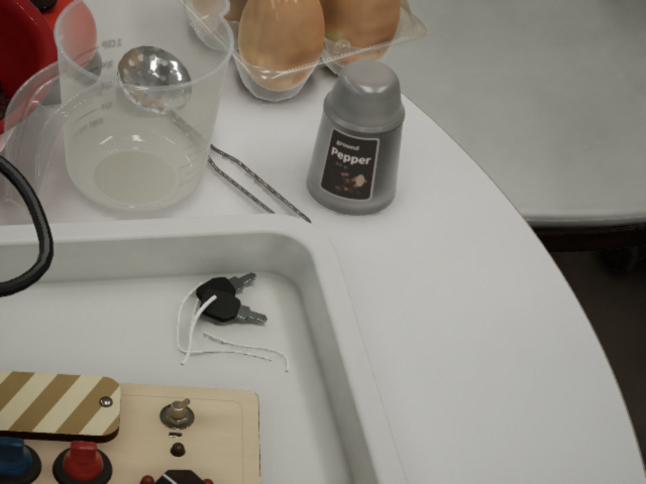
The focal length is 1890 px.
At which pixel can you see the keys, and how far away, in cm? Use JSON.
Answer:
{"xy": [225, 291], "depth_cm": 85.6}

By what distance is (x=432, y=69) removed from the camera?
5.395 feet

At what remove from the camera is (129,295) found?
0.852 m

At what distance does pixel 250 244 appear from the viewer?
86.1 centimetres

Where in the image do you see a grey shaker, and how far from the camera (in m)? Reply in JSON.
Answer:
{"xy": [357, 180], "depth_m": 0.908}

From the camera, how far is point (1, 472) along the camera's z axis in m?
0.721

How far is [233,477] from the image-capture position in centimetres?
74.0

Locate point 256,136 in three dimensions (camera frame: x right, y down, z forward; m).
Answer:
(-0.034, -0.054, 0.960)

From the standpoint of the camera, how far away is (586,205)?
1.475 metres

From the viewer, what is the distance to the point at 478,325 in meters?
0.874

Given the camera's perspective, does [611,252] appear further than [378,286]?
Yes

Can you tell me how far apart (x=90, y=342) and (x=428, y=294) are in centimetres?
16.3

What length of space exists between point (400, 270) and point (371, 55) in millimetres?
145

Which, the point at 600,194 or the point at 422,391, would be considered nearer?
the point at 422,391

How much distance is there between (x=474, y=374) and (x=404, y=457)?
0.209 feet

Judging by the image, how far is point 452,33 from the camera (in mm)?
1713

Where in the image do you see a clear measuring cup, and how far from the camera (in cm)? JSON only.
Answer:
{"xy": [164, 90], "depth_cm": 83.7}

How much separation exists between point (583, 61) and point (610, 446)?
0.896 m

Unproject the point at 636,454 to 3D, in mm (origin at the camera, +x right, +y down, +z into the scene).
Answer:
(137, 93, 824)

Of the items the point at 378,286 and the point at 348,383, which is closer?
the point at 348,383
